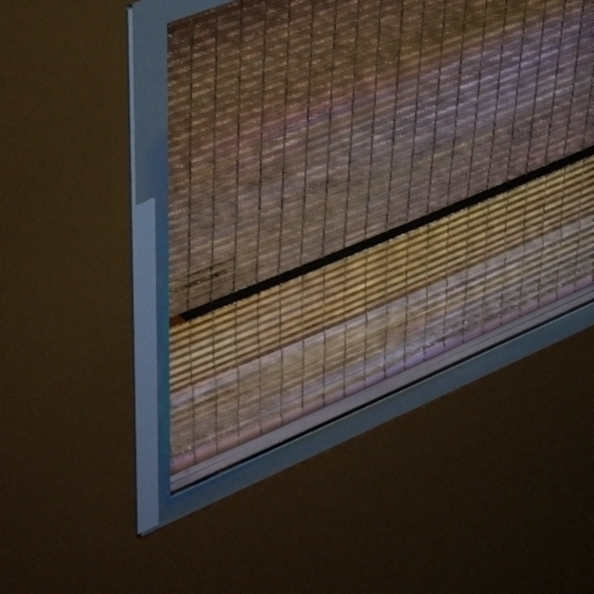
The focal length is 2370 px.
Please tell me the depth of the spot at pixel (33, 343) as seen from the camera. In metres, please.
Answer:
approximately 3.91 m
Give me the range from the camera to the spot at pixel (290, 511). In metres, please.
Answer:
approximately 4.56 m
In this picture, how far from the camera is the spot at pixel (542, 356) in metres?
Answer:
approximately 4.83 m
Estimate how far from the lens the spot at pixel (79, 509) is. In metres, please.
Answer:
approximately 4.18 m
Estimate the camera's range to the spot at pixel (157, 179). In metres, please.
Answer:
approximately 3.90 m
Compute the norm of the vector from the spot at pixel (542, 356) to the spot at pixel (79, 509). In metres, please.
Answer:
approximately 1.13 m
